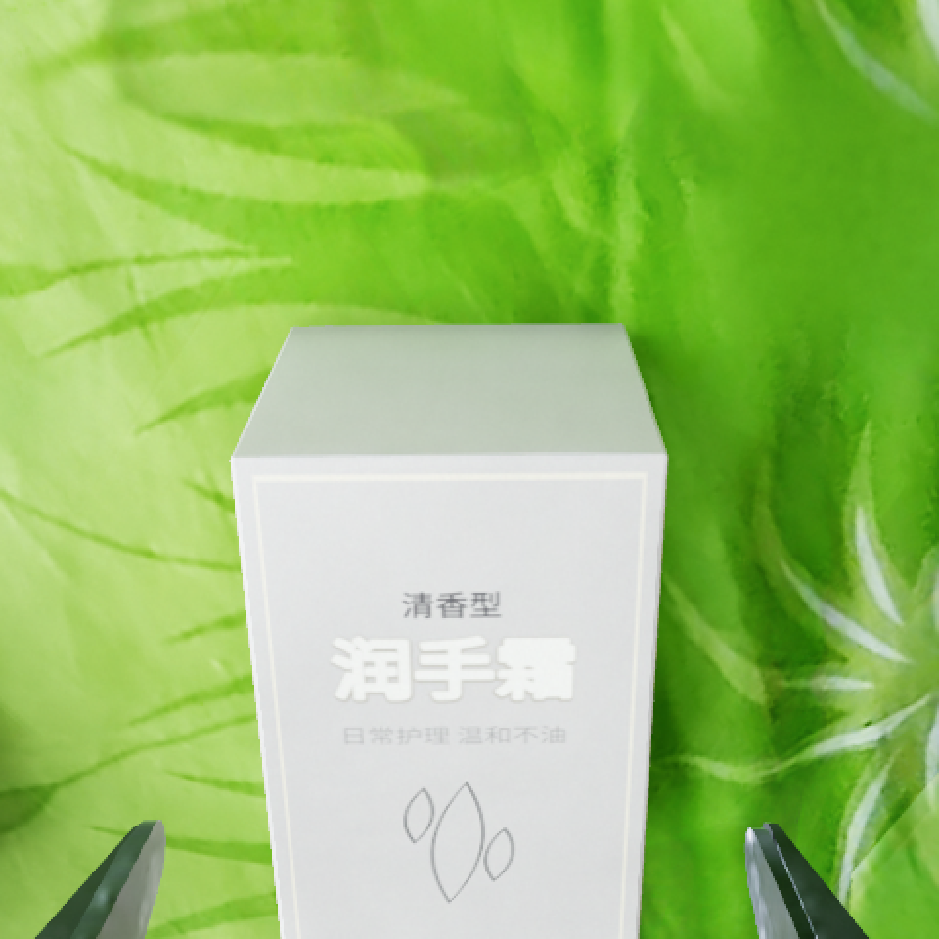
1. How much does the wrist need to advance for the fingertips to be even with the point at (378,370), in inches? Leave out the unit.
1.2
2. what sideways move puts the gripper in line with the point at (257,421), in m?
left by 0.024
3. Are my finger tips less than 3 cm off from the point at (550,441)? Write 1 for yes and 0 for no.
0
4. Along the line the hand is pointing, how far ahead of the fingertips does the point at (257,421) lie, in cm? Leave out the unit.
1.4
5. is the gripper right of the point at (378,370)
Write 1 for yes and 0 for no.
1
